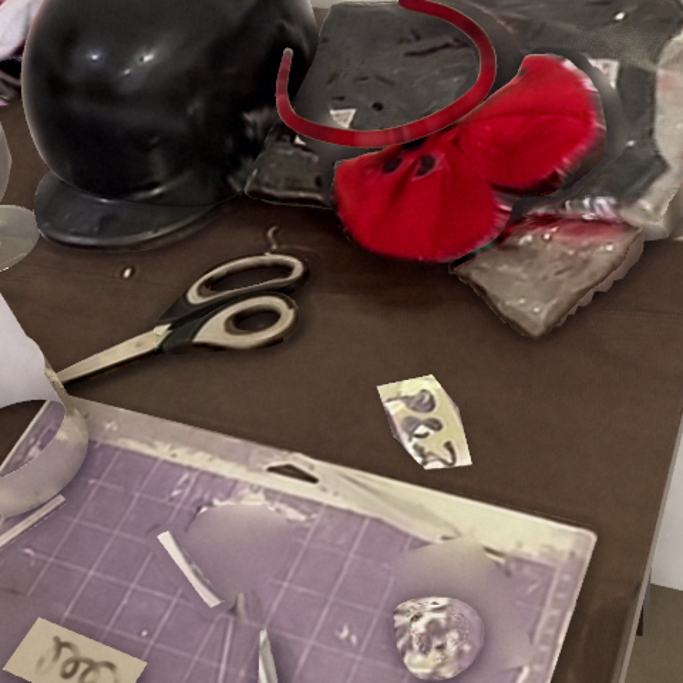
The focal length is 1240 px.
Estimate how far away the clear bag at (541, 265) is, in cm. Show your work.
True span ~ 8.6 cm
Endpoints: (488, 305), (603, 219)
Span in the image = sqrt((603 - 488)**2 + (305 - 219)**2) = 144 px
Distance from the camera = focal length * true span / span in the image = 1240 * 8.6 / 144 = 74.1 cm
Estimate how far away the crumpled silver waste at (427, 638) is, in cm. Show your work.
True span ~ 4.2 cm
Endpoints: (394, 638), (483, 638)
Span in the image = 483 - 394 = 89 px
Distance from the camera = focal length * true span / span in the image = 1240 * 4.2 / 89 = 58.5 cm
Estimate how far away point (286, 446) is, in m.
0.675
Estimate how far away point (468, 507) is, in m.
0.630
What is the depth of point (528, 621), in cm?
58.4
